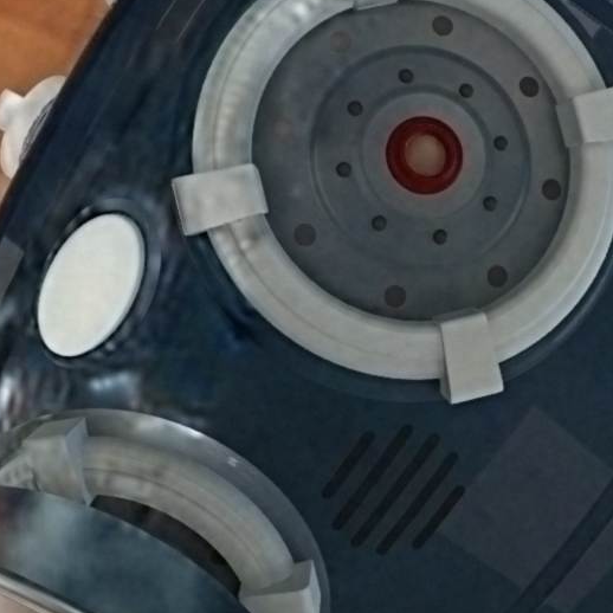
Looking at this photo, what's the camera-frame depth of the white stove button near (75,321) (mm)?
105 millimetres

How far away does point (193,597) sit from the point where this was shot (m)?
0.069 metres

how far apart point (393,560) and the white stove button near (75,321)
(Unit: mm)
80 millimetres

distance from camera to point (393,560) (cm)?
11.5 centimetres

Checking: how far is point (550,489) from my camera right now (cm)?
11.3 centimetres

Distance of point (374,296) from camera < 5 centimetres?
no

